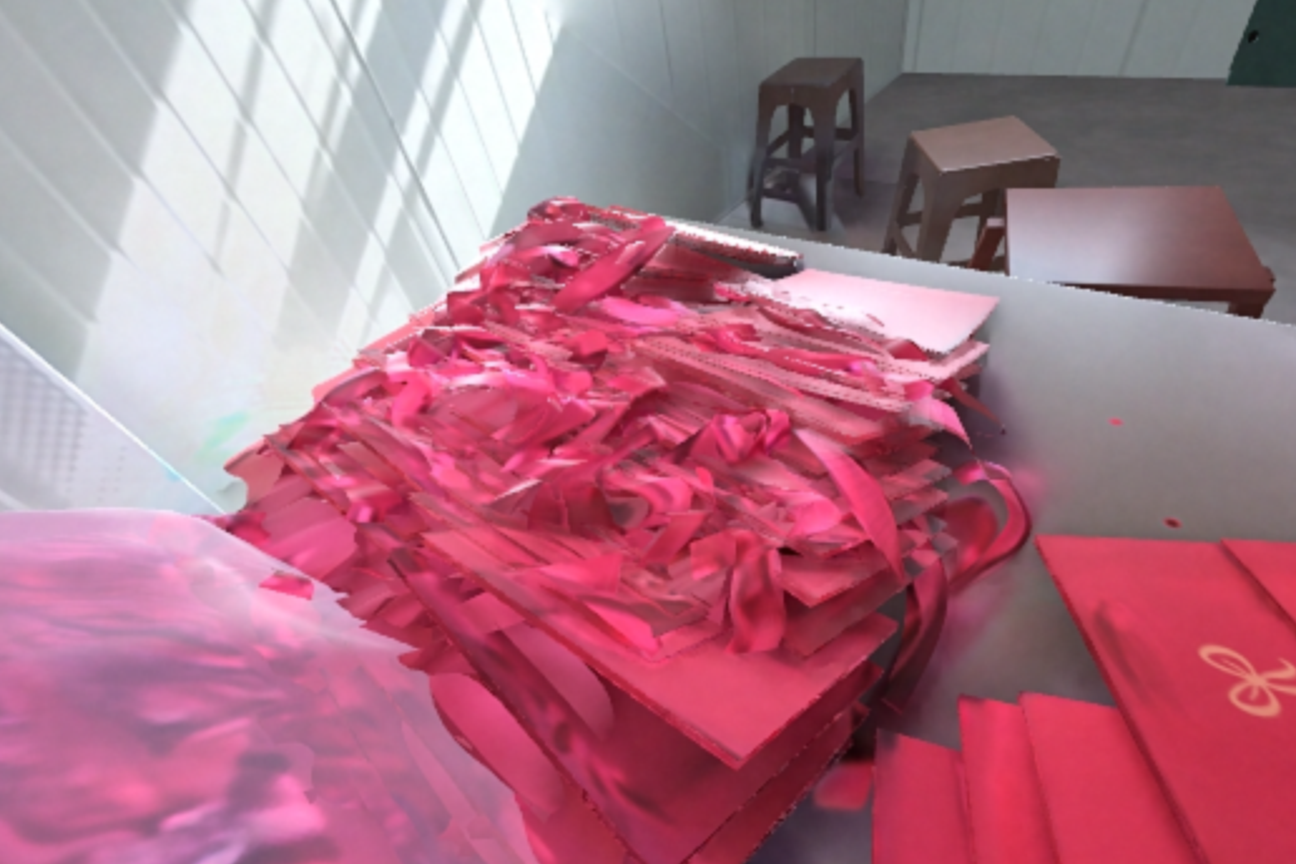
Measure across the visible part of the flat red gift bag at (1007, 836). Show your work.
Real size ~ 2.4 cm
Opposite edges: (972, 843), (1047, 830)
Apparent size = sqrt((1047 - 972)**2 + (843 - 830)**2) = 76 px
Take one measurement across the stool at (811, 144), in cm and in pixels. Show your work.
Real size ~ 38.5 cm
Opposite edges: (756, 144), (863, 144)
Apparent size = 863 - 756 = 107 px
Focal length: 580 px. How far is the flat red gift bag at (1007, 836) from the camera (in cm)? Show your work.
Depth = focal length * real size / apparent size = 580 * 2.4 / 76 = 18.3 cm
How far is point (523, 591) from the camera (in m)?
0.188
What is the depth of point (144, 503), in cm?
103.6
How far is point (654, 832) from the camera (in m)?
0.140
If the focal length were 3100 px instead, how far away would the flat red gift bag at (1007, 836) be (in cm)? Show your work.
Depth = focal length * real size / apparent size = 3100 * 2.4 / 76 = 97.9 cm
